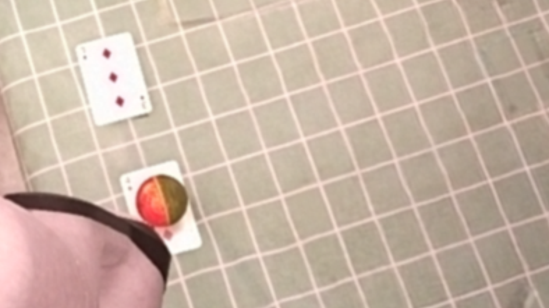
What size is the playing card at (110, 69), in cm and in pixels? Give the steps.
Real size ≈ 8.5 cm
Endpoints: (103, 39), (124, 118)
Size in pixels = √((124 − 103)² + (118 − 39)²) = 82 px
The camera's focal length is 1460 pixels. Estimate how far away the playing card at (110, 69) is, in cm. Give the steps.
Depth = focal length × real size ÷ size in pixels = 1460 × 8.5 ÷ 82 = 151.3 cm
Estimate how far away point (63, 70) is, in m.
1.45
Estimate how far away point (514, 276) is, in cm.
133.9
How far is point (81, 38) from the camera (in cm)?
145.9
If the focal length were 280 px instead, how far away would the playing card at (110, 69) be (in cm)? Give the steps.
Depth = focal length × real size ÷ size in pixels = 280 × 8.5 ÷ 82 = 29.0 cm
